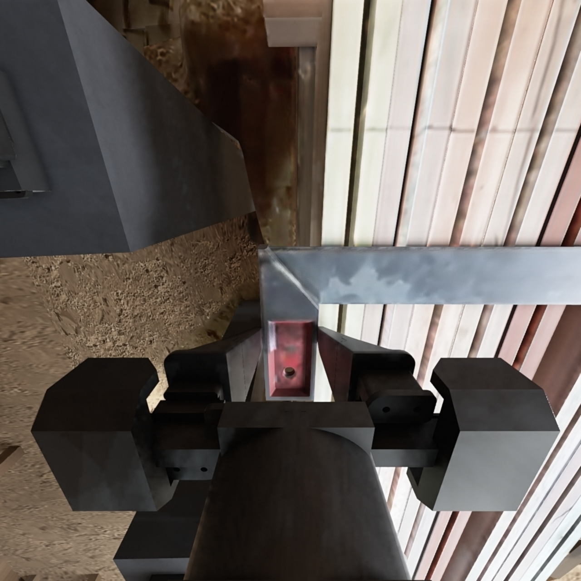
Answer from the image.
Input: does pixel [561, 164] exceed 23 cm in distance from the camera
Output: No.
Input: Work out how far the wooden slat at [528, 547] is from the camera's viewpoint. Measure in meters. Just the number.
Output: 0.296
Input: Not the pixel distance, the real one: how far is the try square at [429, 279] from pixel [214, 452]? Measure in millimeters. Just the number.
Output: 162
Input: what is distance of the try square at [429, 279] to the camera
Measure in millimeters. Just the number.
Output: 165
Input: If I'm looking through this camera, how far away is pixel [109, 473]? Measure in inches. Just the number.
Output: 3.4
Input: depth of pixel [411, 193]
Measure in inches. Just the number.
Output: 6.0
